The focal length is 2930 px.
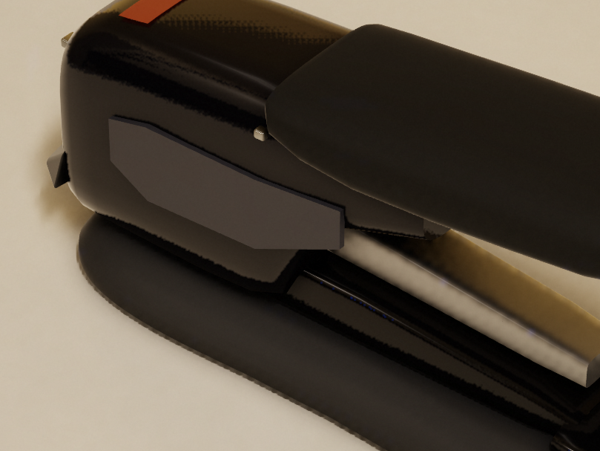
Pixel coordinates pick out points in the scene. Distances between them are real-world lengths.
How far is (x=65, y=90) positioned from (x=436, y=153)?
7.5 centimetres

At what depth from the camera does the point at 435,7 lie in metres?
0.556

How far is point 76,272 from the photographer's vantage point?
49.2 cm

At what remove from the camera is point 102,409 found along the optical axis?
46.4 cm

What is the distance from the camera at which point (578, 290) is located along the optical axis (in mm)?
488

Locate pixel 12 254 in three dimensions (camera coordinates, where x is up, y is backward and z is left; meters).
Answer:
(-0.005, -0.495, 0.049)

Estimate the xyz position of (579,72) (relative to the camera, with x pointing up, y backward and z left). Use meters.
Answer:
(0.028, -0.539, -0.051)

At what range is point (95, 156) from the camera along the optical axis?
0.473 m

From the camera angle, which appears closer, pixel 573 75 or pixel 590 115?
pixel 590 115

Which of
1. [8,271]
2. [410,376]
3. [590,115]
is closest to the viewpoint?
[590,115]

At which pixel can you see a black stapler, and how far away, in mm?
[277,166], 445 mm

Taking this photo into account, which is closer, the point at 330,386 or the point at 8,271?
the point at 330,386

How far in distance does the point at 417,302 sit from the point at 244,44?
4.8 cm

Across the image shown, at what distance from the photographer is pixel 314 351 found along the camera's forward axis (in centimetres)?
46.2

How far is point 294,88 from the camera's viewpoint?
0.440 metres

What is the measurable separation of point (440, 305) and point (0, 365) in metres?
0.074

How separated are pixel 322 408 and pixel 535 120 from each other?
0.207 feet

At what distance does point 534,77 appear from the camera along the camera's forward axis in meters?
0.439
